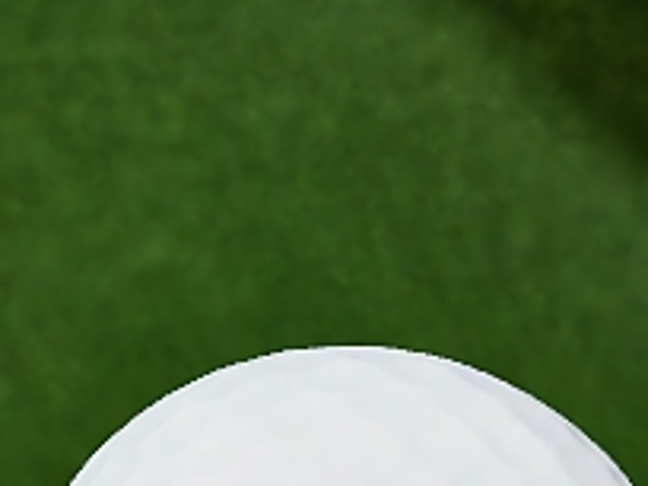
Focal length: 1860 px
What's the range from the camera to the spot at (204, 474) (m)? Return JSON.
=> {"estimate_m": 0.099}
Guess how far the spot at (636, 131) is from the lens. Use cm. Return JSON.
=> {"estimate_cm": 19.4}
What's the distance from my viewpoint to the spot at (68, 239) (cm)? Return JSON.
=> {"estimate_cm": 19.3}
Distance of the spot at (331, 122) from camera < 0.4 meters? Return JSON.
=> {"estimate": true}
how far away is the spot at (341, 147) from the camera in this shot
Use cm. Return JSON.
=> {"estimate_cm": 19.3}
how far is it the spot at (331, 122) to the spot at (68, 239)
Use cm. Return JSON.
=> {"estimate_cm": 3.0}
